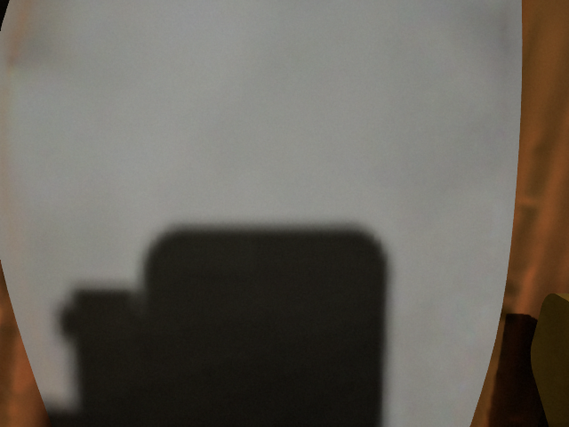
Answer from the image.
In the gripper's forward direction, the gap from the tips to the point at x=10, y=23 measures 1 in.
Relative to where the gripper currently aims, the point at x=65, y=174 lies 1 in left and 1 in up.
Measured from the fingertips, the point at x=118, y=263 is 1 in away.
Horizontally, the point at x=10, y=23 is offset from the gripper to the left.
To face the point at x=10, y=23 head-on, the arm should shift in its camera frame up.
